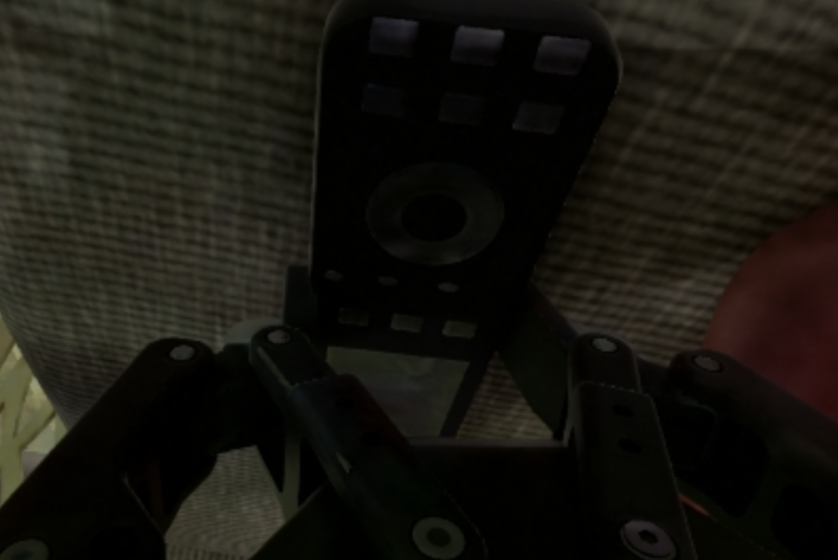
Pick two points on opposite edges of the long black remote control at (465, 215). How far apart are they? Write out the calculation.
True span ≈ 5.2 cm
Endpoints: (312, 198), (554, 225)
Span in pixels = √((554 - 312)² + (225 - 198)²) = 244 px
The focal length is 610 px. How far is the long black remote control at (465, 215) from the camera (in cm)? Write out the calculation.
Depth = focal length · true span / span in pixels = 610 · 5.2 / 244 = 13.0 cm
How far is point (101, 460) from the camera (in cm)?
8.7
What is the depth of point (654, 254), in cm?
16.4
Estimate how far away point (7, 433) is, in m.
0.665
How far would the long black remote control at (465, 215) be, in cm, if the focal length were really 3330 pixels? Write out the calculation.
Depth = focal length · true span / span in pixels = 3330 · 5.2 / 244 = 71.0 cm
